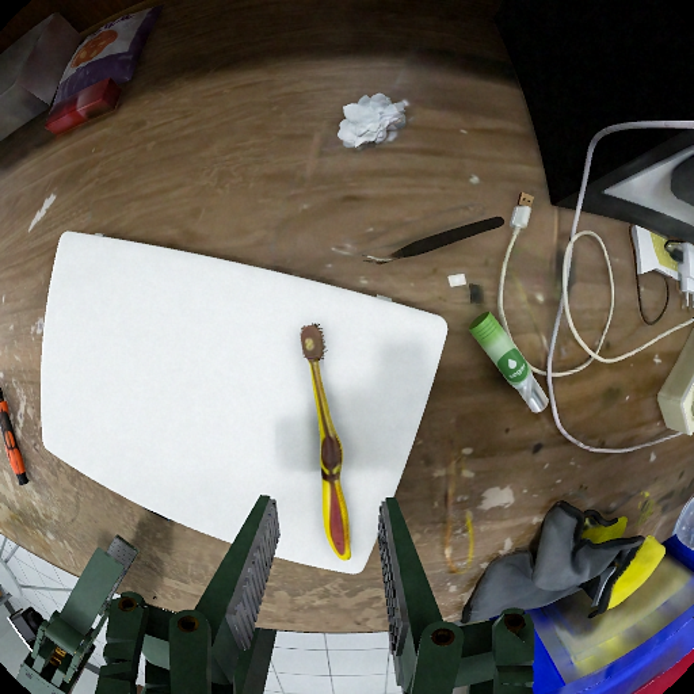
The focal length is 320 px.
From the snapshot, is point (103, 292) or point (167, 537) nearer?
point (103, 292)

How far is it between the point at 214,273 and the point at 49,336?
16.5 centimetres

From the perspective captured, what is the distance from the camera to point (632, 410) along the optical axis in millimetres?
220

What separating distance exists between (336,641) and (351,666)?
272 millimetres

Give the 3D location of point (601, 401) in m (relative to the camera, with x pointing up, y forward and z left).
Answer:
(-0.048, 0.219, -0.223)

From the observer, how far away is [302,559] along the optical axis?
0.196 m

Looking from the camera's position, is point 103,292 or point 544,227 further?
point 544,227

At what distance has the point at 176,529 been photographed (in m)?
0.226

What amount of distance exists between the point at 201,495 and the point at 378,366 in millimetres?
150

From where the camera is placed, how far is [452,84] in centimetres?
20.2

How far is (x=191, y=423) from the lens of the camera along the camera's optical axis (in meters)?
0.186

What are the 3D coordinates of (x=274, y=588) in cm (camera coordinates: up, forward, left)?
(-21.8, 23.0, 6.5)

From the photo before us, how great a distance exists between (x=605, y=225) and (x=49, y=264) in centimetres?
51.8

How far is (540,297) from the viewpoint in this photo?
214 mm

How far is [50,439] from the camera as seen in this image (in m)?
0.190

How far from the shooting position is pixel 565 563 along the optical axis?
0.646 feet
